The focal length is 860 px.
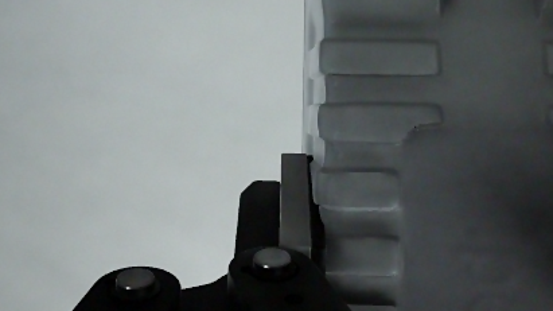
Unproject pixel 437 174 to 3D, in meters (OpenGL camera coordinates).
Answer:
(0.025, -0.003, -0.136)

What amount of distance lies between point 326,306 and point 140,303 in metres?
0.024

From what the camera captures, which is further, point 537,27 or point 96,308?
point 537,27

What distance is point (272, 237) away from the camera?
140 millimetres

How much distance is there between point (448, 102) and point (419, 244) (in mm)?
23

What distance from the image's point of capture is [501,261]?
13.6 centimetres

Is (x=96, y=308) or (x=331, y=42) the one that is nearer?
(x=96, y=308)

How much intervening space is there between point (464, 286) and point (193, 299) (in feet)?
0.142

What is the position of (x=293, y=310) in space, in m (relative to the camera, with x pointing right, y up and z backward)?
(0.002, -0.020, -0.112)

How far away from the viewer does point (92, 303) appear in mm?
113

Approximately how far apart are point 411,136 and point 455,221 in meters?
0.015

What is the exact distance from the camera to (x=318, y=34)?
0.509 feet

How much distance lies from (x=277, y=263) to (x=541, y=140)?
4.8 cm

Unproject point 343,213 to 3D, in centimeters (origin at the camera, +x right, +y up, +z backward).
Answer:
(1.1, -0.9, -13.5)

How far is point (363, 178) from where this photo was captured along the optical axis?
0.440 feet

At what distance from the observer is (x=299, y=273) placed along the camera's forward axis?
12.0cm

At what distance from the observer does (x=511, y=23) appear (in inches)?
5.50

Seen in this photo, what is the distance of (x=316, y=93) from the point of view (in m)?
0.154

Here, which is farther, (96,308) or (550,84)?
(550,84)

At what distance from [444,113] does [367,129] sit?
0.013 meters

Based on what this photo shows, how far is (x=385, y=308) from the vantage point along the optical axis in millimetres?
135
